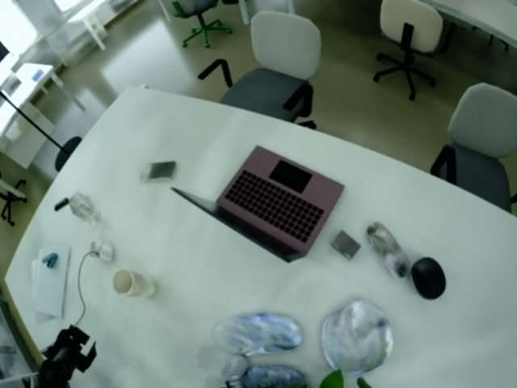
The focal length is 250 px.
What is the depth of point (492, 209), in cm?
60.2
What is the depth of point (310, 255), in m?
0.673
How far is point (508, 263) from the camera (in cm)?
51.8
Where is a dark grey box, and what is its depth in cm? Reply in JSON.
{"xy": [342, 246], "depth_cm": 63.2}
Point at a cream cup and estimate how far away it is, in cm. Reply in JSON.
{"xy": [136, 284], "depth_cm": 59.9}
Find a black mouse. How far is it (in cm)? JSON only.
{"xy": [430, 286], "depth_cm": 49.2}
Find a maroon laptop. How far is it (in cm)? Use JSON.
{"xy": [283, 222], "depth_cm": 70.6}
